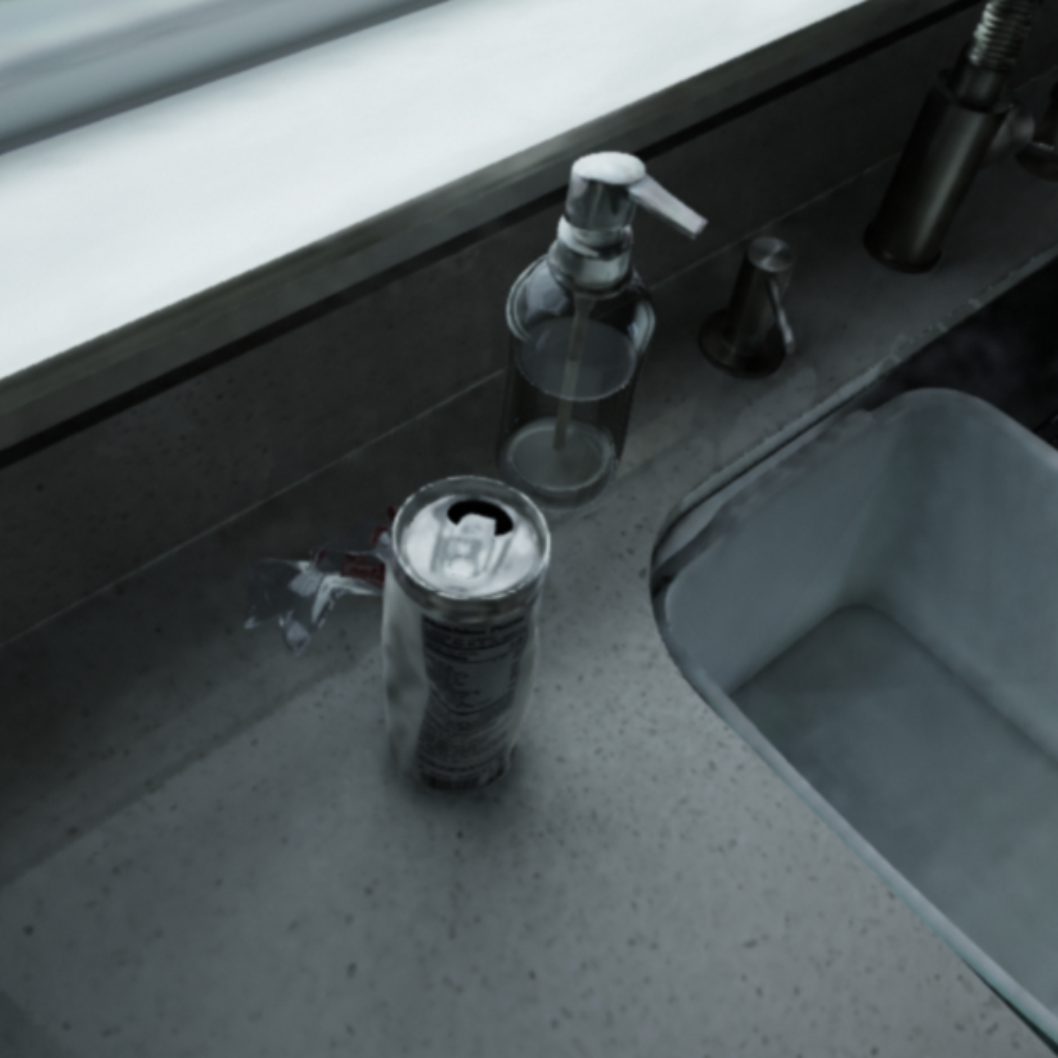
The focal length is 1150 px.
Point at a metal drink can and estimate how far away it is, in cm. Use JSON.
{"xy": [451, 638], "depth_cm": 39.4}
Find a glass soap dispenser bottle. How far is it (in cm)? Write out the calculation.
Position in the image: (593, 350)
Edge pixels: (503, 373), (634, 398)
Apparent span = √((634 − 503)² + (398 − 373)²) = 133 px
Physical span ≈ 6.3 cm
Depth = focal length × physical span / apparent span = 1150 × 6.3 / 133 = 54.5 cm
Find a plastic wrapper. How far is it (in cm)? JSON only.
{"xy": [270, 591], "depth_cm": 54.1}
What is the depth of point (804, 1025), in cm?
47.2
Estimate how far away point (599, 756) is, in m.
0.526
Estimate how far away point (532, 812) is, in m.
0.507
